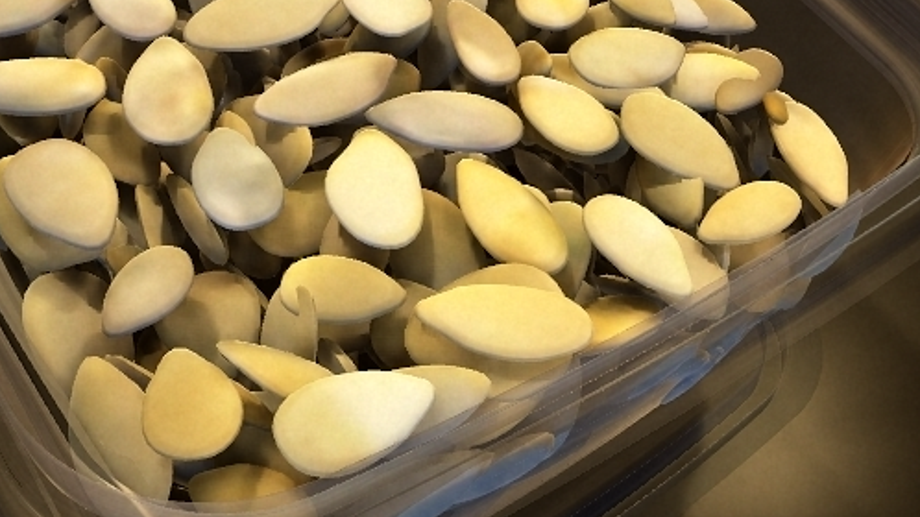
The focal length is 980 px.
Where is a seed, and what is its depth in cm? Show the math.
Pixel: (61, 178)
Edges: (5, 165), (118, 213)
Size in pixels = √((118 − 5)² + (213 − 165)²) = 123 px
Actual size ≈ 1.5 cm
Depth = focal length × actual size ÷ size in pixels = 980 × 1.5 ÷ 123 = 12.0 cm
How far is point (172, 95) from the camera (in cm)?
12.4
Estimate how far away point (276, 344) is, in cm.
11.1
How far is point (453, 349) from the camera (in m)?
0.110
